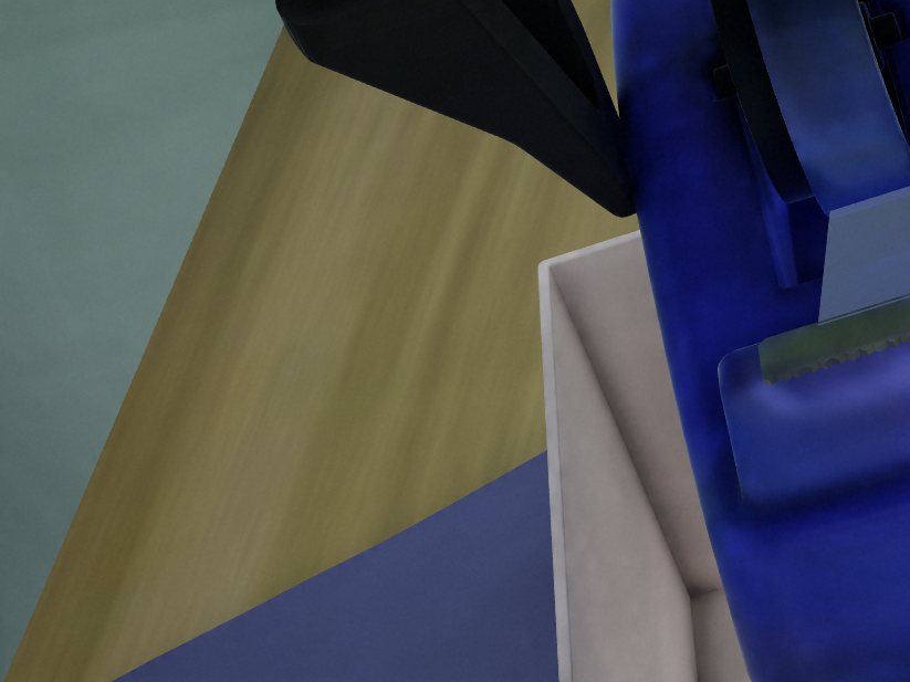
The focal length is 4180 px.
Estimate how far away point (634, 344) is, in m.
0.633
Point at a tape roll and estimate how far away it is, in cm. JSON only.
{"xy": [816, 122], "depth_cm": 51.3}
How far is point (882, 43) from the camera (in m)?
0.529
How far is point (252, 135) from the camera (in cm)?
84.7
